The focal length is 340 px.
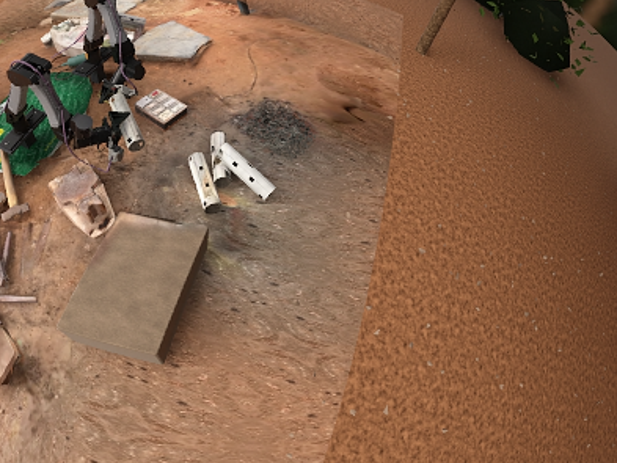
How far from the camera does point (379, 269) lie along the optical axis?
3.775 ft

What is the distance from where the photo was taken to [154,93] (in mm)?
1242

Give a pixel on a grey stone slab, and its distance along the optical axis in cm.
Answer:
(189,44), 145.9 cm

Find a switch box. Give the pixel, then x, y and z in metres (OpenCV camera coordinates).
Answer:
(170, 112), at (-0.551, -0.479, 1.219)

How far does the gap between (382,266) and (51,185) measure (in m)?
1.215

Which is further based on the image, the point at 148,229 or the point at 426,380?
the point at 426,380

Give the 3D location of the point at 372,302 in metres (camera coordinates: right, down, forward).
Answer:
(0.212, 0.231, 1.081)

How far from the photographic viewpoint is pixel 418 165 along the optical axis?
1.486 m

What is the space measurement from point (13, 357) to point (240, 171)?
35.64 inches

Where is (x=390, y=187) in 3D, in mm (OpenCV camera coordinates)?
(338, -178, 1359)

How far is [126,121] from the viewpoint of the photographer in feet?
3.163

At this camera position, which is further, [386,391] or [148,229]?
[386,391]

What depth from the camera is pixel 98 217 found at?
3.129 feet

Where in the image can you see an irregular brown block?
(74, 200)

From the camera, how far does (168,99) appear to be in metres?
1.256

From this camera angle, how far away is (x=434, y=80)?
197.6 cm

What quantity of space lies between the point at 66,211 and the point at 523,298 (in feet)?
6.105

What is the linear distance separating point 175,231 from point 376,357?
70.9 centimetres

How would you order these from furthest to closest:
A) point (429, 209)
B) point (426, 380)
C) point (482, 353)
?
point (429, 209), point (482, 353), point (426, 380)

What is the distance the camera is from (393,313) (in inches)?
42.70
